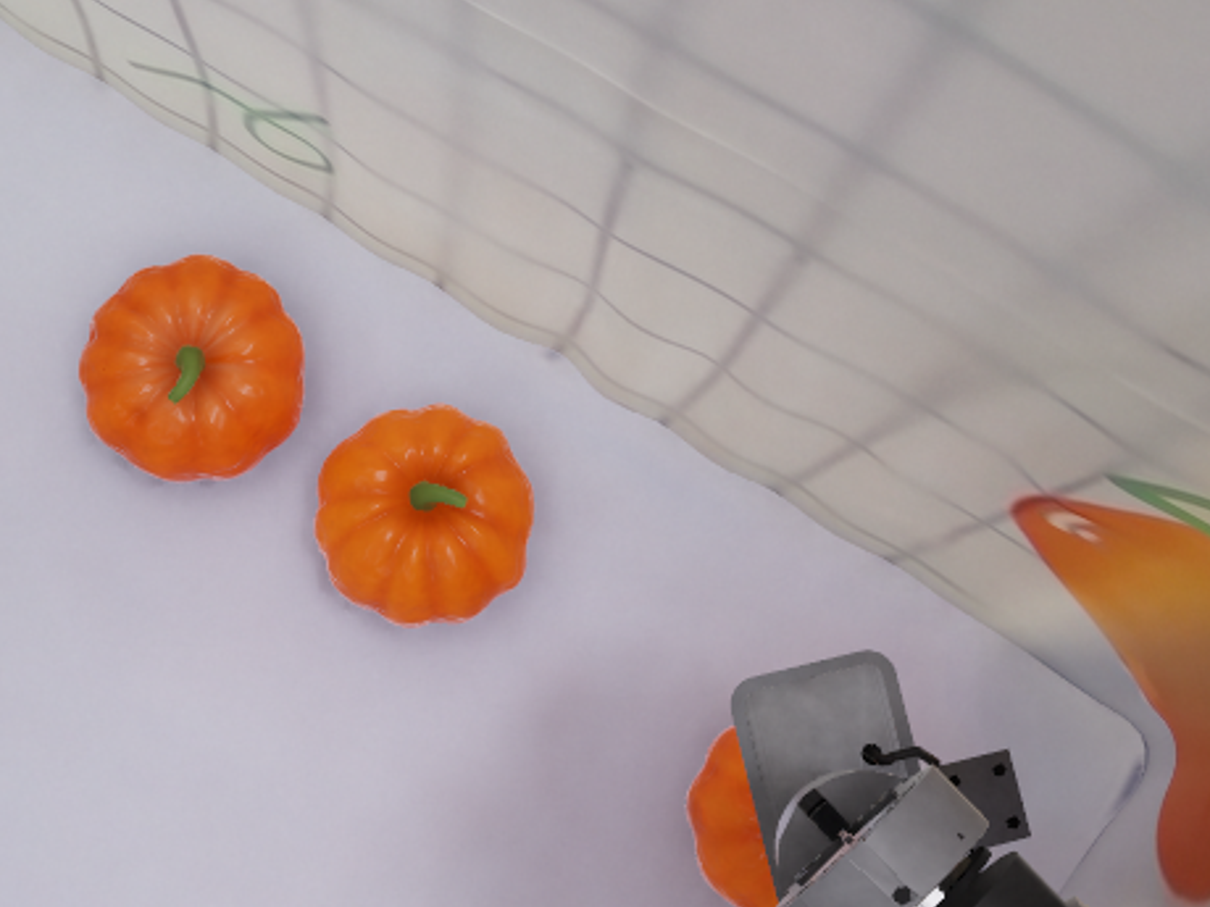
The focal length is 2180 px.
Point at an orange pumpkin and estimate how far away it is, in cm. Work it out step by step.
Location: (182, 337)
Endpoints: (79, 369), (305, 369)
Size in pixels = 305 - 79 = 226 px
True size ~ 8.3 cm
Distance = focal length * true size / size in pixels = 2180 * 8.3 / 226 = 80.1 cm
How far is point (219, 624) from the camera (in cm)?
83.8
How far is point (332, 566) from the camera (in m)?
0.804
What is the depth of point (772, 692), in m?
0.571
